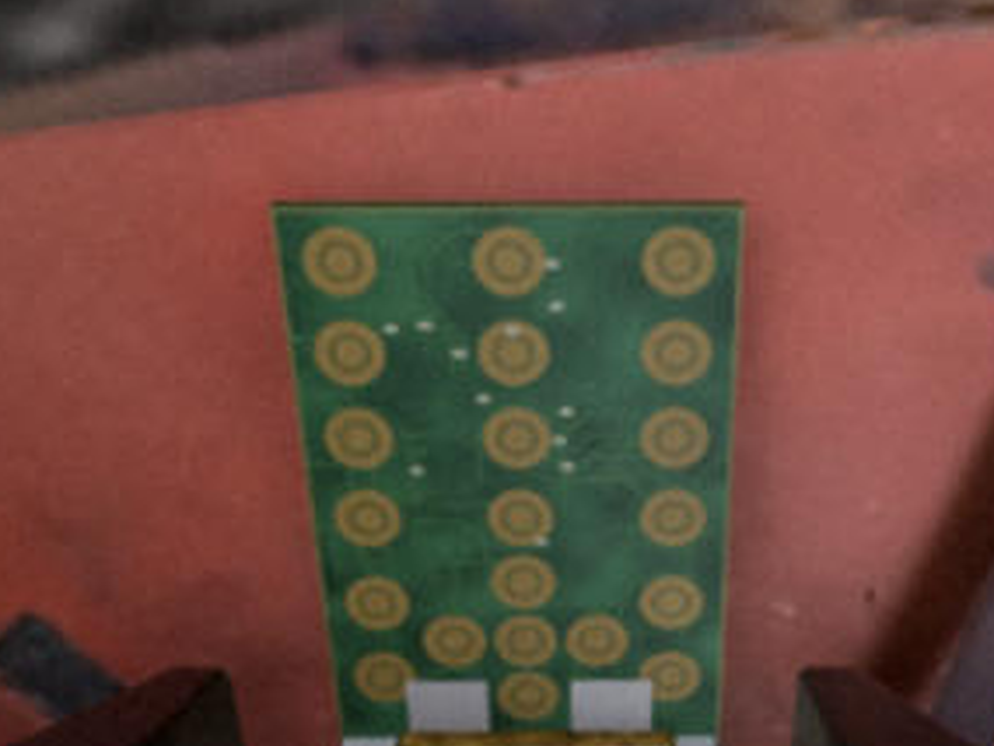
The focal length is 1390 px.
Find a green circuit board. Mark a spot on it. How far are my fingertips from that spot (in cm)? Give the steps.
Where the fingertips would meet: at (516, 705), depth ≈ 10.3 cm
Green circuit board: at (558, 530), depth ≈ 11.0 cm
Forward = object depth − fingertip depth = 11.0 − 10.3 = 0.7 cm
Right of the fingertips ≈ 0.3 cm
Down from the fingertips ≈ -1.3 cm
Straight-line distance = √(forward² + right² + down²) = √(0.7² + 0.3² + (-1.3)²) = 1.5 cm
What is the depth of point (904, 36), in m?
0.093
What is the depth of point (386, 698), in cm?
11.9
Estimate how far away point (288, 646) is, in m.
0.118
